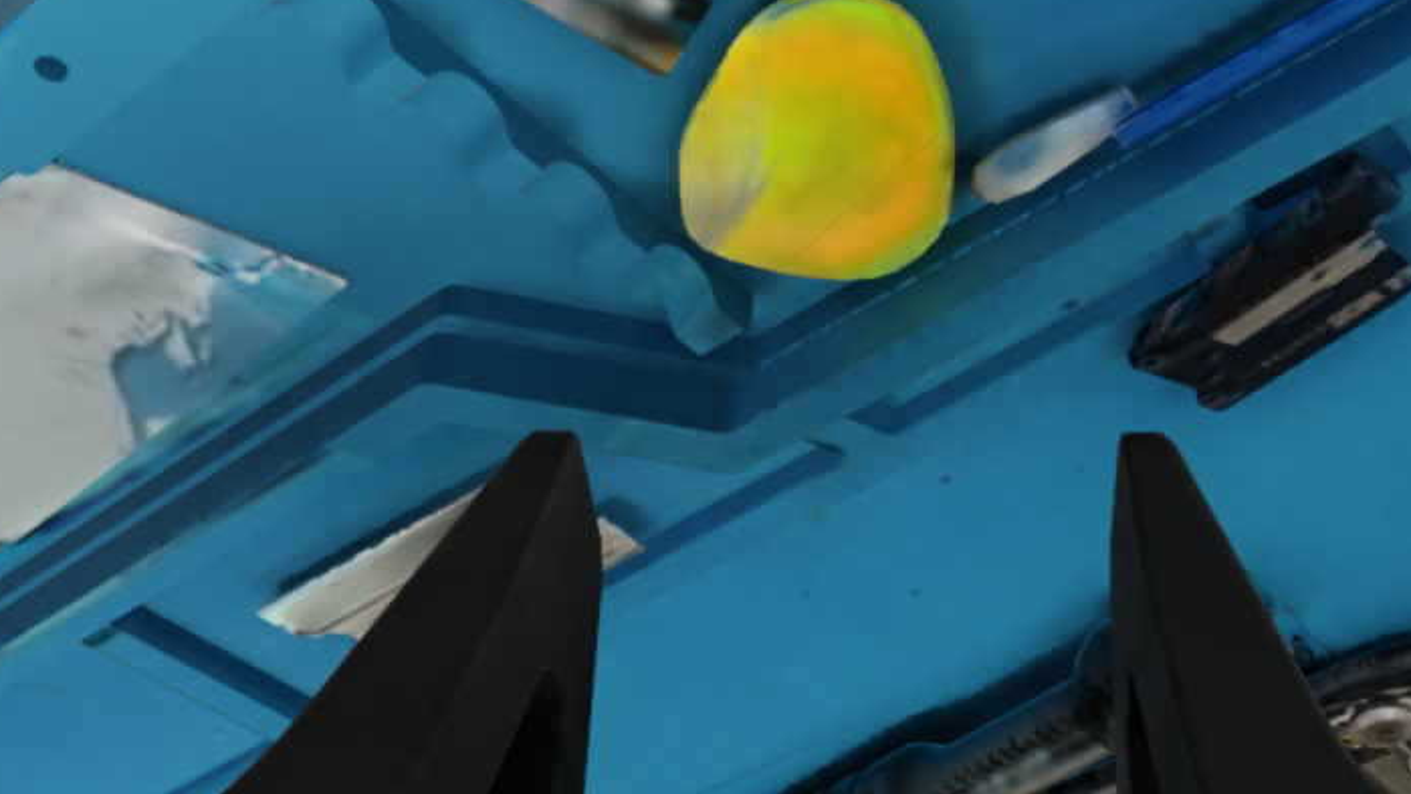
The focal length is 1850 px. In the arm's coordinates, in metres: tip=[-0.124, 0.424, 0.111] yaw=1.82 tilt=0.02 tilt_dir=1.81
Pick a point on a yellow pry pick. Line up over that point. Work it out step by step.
Yellow pry pick: at (832, 102)
Spot straight below the gripper: (864, 162)
Error right in the image ~ -0.003 m
Error up in the image ~ 0.006 m
Image right, in the arm's axes = (cos(yaw), sin(yaw)) = (cos(1.82), sin(1.82)) = (-0.247, 0.969)
Image up, in the arm's axes = (-sin(yaw), cos(yaw)) = (-0.969, -0.247)
Move = error right * image right + error up * image up = -0.003 * (-0.247, 0.969) + 0.006 * (-0.969, -0.247) = (-0.005, -0.004) m
Target = tip + move = (-0.124, 0.424) + (-0.005, -0.004) = (-0.129, 0.420) m
Distance to move = sqrt((-0.005)**2 + (-0.004)**2) = 0.006 m
Lined up to begin with (within 0.02 m)? 0.006 < 0.02, so yes
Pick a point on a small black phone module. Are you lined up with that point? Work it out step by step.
Small black phone module: at (1331, 263)
Spot straight below the gripper: (864, 162)
Error right in the image ~ 0.038 m
Error up in the image ~ -0.009 m
Image right, in the arm's axes = (cos(yaw), sin(yaw)) = (cos(1.82), sin(1.82)) = (-0.247, 0.969)
Image up, in the arm's axes = (-sin(yaw), cos(yaw)) = (-0.969, -0.247)
Move = error right * image right + error up * image up = 0.038 * (-0.247, 0.969) + (-0.009) * (-0.969, -0.247) = (-0.001, 0.039) m
Target = tip + move = (-0.124, 0.424) + (-0.001, 0.039) = (-0.125, 0.463) m
Distance to move = sqrt((-0.001)**2 + 0.039**2) = 0.039 m
Lined up (within 0.02 m)? 0.039 >= 0.02, so no
